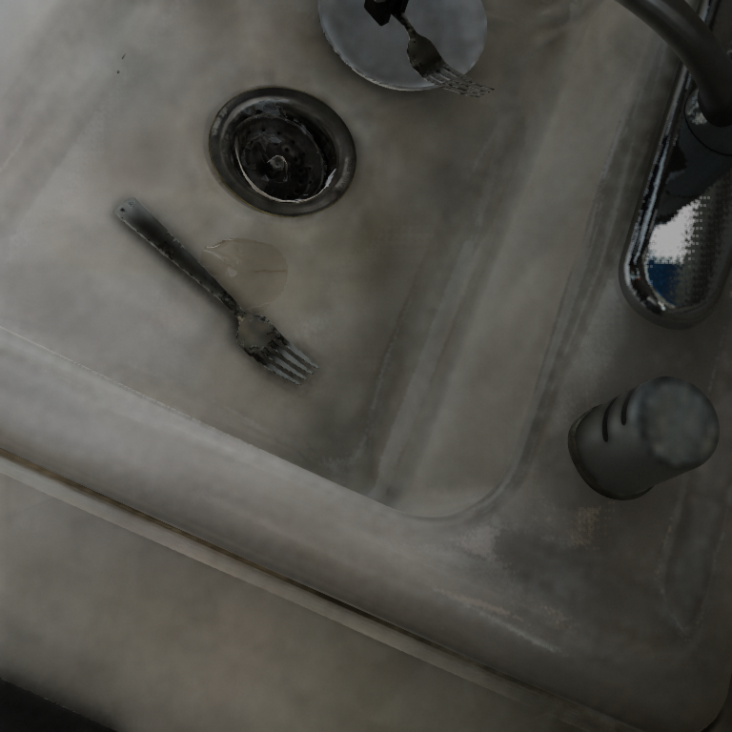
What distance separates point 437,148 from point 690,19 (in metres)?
0.32

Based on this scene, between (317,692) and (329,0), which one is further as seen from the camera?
(329,0)

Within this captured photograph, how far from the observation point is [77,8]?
1.961ft

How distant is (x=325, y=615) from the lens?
342mm

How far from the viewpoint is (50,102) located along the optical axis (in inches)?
23.11

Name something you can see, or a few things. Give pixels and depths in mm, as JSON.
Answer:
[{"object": "air gap cap", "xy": [633, 445], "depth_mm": 334}]

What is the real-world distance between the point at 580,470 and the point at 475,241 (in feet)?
0.93

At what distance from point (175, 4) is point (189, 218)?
191 mm

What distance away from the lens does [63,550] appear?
0.33 m

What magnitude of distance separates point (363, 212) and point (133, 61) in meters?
0.21

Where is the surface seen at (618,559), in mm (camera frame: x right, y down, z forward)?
(113, 87, 368)

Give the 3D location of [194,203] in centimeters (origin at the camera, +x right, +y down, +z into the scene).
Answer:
(-12.5, -11.9, 59.6)

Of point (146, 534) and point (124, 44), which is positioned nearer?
point (146, 534)

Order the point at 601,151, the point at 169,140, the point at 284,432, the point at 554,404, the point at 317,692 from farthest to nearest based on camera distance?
the point at 169,140 > the point at 284,432 > the point at 601,151 > the point at 554,404 > the point at 317,692

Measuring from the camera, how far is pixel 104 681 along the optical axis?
316 millimetres

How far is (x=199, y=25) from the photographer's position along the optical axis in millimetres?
648

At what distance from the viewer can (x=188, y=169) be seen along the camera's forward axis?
0.60m

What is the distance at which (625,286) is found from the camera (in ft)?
1.35
